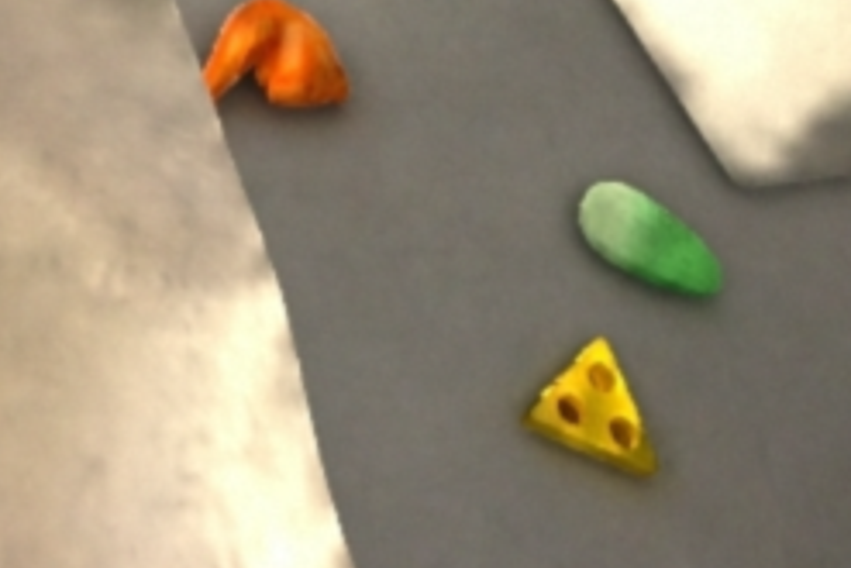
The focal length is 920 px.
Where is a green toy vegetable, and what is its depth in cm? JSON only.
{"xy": [673, 246], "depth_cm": 39.4}
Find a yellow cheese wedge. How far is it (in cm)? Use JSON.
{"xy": [614, 435], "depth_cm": 33.6}
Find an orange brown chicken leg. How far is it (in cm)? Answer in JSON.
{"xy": [304, 74], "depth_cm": 35.5}
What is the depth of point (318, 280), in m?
0.325
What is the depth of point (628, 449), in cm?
32.9
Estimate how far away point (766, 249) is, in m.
0.438
